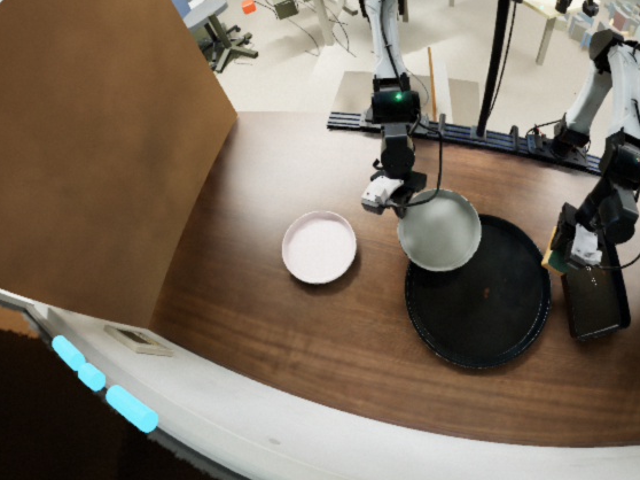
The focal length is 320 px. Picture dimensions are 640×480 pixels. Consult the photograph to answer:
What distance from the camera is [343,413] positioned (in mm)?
614

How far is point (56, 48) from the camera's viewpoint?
38.1 centimetres

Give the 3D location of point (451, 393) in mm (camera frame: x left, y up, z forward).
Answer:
(-285, -336, 594)

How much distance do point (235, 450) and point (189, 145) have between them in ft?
2.673

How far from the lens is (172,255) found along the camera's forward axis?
0.896 meters

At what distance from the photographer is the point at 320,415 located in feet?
1.828

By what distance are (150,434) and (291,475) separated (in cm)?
17.9

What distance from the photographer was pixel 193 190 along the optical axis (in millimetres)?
929

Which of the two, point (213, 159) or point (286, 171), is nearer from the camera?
point (286, 171)

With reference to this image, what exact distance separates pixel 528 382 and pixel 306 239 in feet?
2.111

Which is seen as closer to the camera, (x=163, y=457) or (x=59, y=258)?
(x=163, y=457)

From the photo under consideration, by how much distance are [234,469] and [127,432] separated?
13.4cm

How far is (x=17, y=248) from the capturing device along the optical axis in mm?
414

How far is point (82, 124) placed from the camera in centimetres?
50.3

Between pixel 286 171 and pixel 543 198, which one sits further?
pixel 286 171

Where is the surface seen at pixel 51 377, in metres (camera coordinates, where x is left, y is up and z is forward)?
(0.368, -0.190, 0.293)

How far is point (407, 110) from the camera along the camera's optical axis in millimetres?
506
